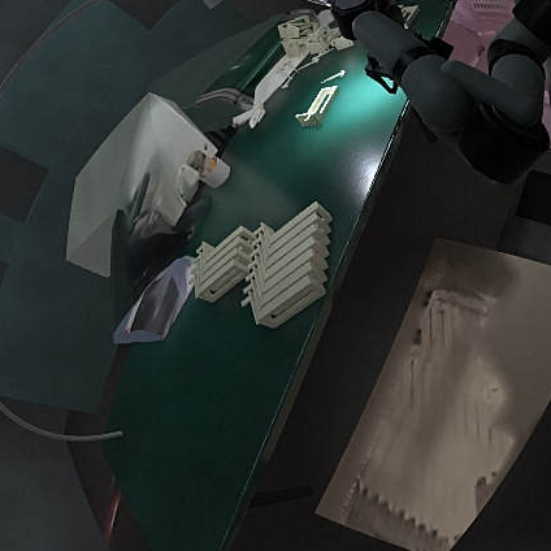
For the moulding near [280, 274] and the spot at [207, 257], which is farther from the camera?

spot at [207, 257]

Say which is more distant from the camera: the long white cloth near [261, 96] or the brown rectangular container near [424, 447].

long white cloth

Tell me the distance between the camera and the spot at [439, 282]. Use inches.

29.0

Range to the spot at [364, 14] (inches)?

14.2

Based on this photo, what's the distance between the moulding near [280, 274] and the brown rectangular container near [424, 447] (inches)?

18.6

